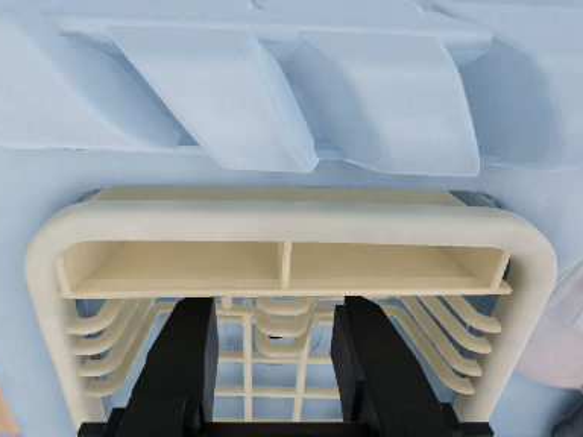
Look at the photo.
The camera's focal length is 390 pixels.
How far is the point at (299, 370) to the dish rack at (164, 249)?
1: 0.176 m
2: 0.104 m
2: 0.104 m
Depth ordering question: the point at (275, 279) in front of the point at (299, 370) relative to the camera?
1: Yes
2: No
1: Yes
Please tell me the depth of the dish rack at (164, 249) as seen from the camera.
1: 0.188 m
2: 0.120 m
2: 0.120 m
What's the range from the camera to the point at (359, 352)?
1: 0.104 m
2: 0.190 m
1: 0.104 m
Please tell me whether the point at (356, 411) or the point at (571, 6) is farther from the camera.
1: the point at (571, 6)
2: the point at (356, 411)
2: the point at (356, 411)
Depth of the point at (524, 240) from the viewer?
1: 0.171 m
2: 0.091 m
3: 0.321 m
2: 0.091 m
What is the true 3D distance from the point at (359, 352) to the point at (275, 279)?
1: 0.048 m
2: 0.030 m
2: 0.030 m
